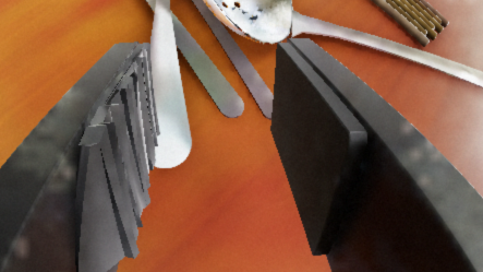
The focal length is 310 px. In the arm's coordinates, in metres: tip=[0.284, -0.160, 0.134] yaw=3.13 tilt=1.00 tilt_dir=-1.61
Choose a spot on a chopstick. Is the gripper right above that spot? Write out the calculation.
Chopstick: pixel (437, 28)
Spot straight below the gripper: (208, 150)
Gap right in the picture ≈ 0.158 m
Gap up in the picture ≈ 0.079 m
Picture right, in the arm's axes = (cos(yaw), sin(yaw)) = (cos(3.13), sin(3.13)) = (-1.000, 0.012)
Picture up, in the arm's axes = (-sin(yaw), cos(yaw)) = (-0.012, -1.000)
Move = gap right × picture right + gap up × picture up = 0.158 × (-1.000, 0.012) + 0.079 × (-0.012, -1.000) = (-0.159, -0.077) m
New position = tip + move = (0.284, -0.160) + (-0.159, -0.077) = (0.125, -0.237) m
Length of the move = √((-0.159)² + (-0.077)²) = 0.177 m
Lined up (within 0.02 m)? 0.177 ≥ 0.02, so no
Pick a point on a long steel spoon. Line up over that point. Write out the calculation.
Long steel spoon: pixel (218, 32)
Spot straight below the gripper: (208, 150)
Gap right in the picture ≈ 0.006 m
Gap up in the picture ≈ 0.061 m
Picture right, in the arm's axes = (cos(yaw), sin(yaw)) = (cos(3.13), sin(3.13)) = (-1.000, 0.012)
Picture up, in the arm's axes = (-sin(yaw), cos(yaw)) = (-0.012, -1.000)
Move = gap right × picture right + gap up × picture up = 0.006 × (-1.000, 0.012) + 0.061 × (-0.012, -1.000) = (-0.007, -0.061) m
New position = tip + move = (0.284, -0.160) + (-0.007, -0.061) = (0.277, -0.221) m
Length of the move = √((-0.007)² + (-0.061)²) = 0.061 m
Lined up before the move (within 0.02 m)? 0.061 ≥ 0.02, so no
